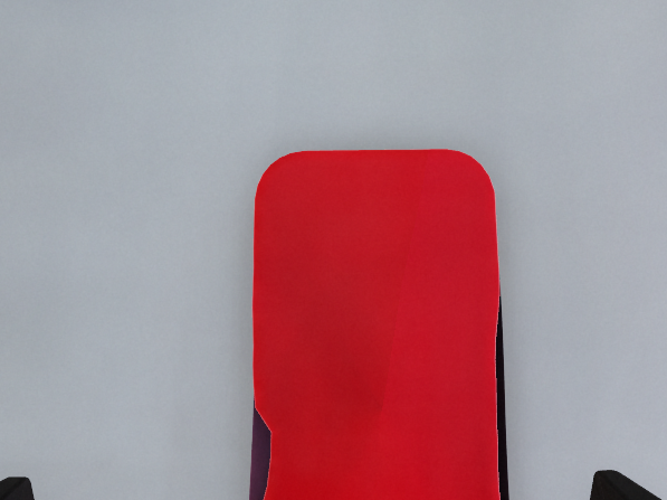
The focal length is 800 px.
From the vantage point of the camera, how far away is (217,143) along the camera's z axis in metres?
0.186

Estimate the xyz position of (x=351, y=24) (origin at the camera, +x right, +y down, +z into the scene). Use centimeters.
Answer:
(0.4, -5.4, 19.3)

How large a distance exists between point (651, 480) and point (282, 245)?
93 millimetres

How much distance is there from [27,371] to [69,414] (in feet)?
0.044

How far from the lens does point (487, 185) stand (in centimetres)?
16.0

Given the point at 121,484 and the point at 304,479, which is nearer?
the point at 304,479

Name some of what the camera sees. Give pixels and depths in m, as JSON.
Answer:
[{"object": "red whiteboard eraser", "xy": [358, 446], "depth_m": 0.148}]

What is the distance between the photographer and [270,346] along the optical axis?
152mm

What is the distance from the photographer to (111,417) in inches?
6.73

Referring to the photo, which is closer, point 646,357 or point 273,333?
point 273,333

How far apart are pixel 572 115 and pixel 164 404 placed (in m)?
0.114

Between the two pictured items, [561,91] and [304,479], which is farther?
[561,91]

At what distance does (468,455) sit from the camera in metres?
0.147

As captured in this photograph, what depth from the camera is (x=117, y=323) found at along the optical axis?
176 millimetres

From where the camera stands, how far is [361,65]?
0.624 ft

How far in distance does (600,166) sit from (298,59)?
7.5cm

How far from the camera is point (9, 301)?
17.7 cm

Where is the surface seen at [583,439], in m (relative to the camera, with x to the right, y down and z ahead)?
(0.054, 0.040, 0.169)
